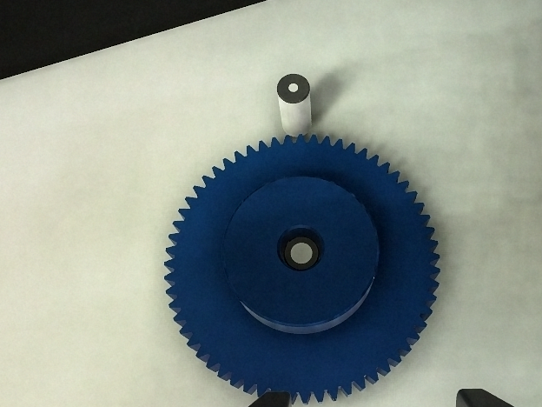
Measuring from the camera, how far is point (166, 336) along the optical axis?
15.7 cm

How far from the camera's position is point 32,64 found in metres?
0.19

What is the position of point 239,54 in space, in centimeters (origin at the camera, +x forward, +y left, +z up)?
(18.0, 0.8, 4.0)

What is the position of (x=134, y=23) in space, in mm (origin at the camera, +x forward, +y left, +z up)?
(194, 39, 51)

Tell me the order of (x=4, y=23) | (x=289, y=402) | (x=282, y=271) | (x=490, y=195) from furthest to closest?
1. (x=4, y=23)
2. (x=490, y=195)
3. (x=282, y=271)
4. (x=289, y=402)

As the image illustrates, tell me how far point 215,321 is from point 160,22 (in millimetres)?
92

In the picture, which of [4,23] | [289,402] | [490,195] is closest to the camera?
[289,402]

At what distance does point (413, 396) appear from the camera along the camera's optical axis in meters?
0.15

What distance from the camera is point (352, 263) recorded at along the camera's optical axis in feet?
0.45

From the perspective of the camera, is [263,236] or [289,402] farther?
[263,236]

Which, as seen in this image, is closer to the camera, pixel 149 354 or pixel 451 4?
pixel 149 354

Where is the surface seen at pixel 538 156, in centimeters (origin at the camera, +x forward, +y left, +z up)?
(16.4, -6.8, 1.2)

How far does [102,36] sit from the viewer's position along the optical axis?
0.19 m

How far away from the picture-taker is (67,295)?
162 millimetres

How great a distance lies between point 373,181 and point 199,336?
5.3 centimetres

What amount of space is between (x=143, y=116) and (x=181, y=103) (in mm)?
10

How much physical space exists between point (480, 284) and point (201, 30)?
0.328 feet

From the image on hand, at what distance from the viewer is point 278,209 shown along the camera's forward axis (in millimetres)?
143

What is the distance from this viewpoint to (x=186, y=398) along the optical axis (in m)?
0.15

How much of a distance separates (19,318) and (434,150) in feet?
0.36

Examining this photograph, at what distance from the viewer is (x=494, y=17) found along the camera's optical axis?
0.18 m

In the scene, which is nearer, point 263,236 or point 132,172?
point 263,236
